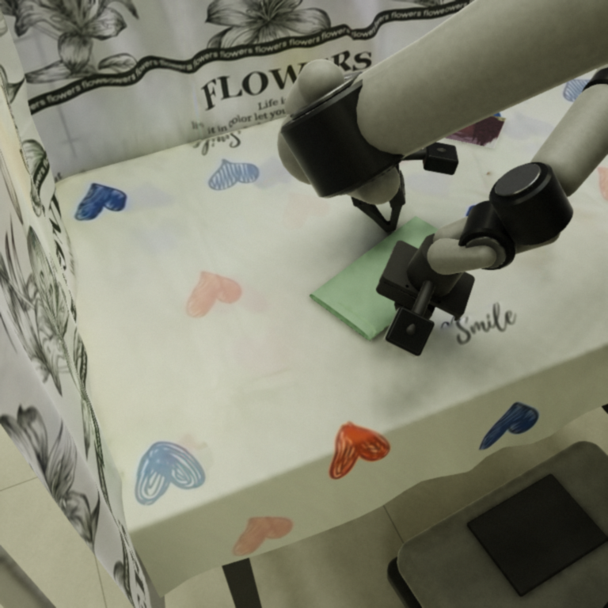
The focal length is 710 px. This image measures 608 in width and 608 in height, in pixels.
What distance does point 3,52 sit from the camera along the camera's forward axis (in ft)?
2.821

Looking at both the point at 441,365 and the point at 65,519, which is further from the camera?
the point at 65,519

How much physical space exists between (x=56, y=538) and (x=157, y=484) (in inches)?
34.74

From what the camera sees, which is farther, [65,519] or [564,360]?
[65,519]

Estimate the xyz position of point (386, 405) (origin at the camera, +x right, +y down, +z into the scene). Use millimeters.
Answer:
(96, 118, 820)

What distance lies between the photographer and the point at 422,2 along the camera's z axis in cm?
116.1

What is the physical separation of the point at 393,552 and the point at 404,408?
2.469 ft

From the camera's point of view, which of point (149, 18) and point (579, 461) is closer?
point (149, 18)

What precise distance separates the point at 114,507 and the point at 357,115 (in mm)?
440

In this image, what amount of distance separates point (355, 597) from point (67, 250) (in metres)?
0.888

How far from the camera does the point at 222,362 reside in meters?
0.872

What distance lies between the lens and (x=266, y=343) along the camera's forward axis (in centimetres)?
88.9

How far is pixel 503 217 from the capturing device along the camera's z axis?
682 millimetres

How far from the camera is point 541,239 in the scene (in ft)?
2.228

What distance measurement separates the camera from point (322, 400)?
829 millimetres

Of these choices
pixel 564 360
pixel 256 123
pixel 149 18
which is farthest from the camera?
pixel 256 123

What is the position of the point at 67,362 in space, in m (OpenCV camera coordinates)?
(-0.220, 0.054, 0.659)

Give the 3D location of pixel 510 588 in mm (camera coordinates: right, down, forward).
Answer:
(350, 483, 1203)

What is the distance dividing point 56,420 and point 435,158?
0.614 meters

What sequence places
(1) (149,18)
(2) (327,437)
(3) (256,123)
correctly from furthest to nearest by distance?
(3) (256,123)
(1) (149,18)
(2) (327,437)

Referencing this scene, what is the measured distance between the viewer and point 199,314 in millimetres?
926

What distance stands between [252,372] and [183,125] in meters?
0.491

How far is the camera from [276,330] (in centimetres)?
90.2
